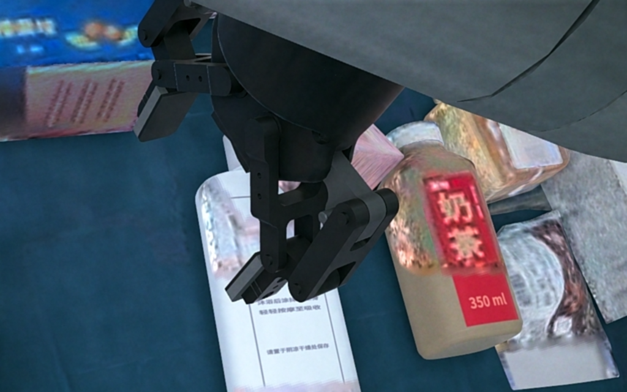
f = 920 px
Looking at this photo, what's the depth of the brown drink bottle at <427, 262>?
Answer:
Its depth is about 58.3cm.
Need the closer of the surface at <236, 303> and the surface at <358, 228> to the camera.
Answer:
The surface at <358, 228> is closer.
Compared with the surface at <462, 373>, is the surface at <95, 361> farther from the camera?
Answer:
No.
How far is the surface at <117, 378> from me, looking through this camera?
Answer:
Estimated at 52.4cm.
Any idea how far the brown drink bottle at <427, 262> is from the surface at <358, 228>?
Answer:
approx 24.6cm
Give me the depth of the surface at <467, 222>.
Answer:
59.4cm.
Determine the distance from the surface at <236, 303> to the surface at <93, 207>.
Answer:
Straight line: 10.8cm.
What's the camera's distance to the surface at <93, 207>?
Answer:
56.0cm from the camera.
